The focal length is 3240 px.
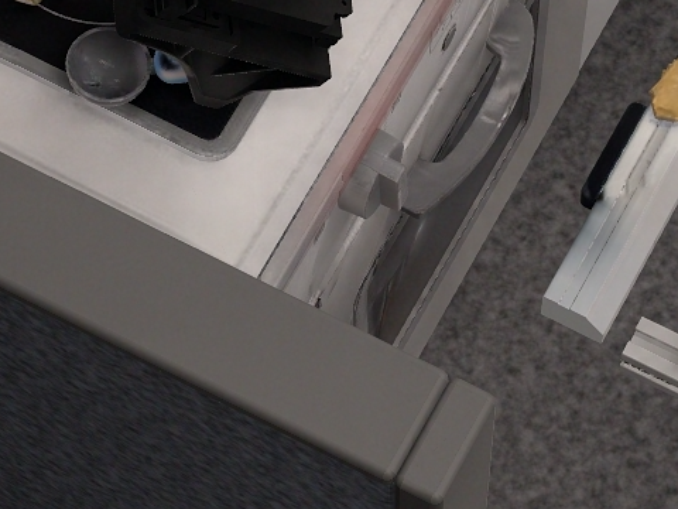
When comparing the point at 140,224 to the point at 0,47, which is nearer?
the point at 140,224

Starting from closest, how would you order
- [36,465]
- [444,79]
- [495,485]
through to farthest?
[36,465] < [444,79] < [495,485]

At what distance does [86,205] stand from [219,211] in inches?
10.96

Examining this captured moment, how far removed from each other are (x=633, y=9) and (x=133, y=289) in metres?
1.09

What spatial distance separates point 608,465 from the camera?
6.639 feet

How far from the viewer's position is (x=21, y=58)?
1.42 m

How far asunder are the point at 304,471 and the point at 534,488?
0.91 meters

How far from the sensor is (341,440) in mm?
1083

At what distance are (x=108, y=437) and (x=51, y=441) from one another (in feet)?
0.17

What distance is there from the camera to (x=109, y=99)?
4.564ft

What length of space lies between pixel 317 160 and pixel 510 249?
69.2 centimetres

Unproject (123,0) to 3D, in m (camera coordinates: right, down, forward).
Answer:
(-0.085, -0.100, 1.279)

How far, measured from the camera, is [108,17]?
1427 mm

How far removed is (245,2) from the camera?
128.2 cm

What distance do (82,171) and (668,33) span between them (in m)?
0.82

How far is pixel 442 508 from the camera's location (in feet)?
3.56

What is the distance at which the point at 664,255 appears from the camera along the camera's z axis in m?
2.08

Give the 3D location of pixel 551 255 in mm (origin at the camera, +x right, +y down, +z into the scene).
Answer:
(137, 0, 2081)

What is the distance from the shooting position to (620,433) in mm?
2032

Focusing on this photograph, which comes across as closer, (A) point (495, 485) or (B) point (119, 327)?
(B) point (119, 327)

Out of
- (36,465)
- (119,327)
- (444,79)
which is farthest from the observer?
(444,79)

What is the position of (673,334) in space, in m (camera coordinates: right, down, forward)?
(0.143, 0.034, 1.387)

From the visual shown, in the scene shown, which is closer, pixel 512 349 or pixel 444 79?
pixel 444 79
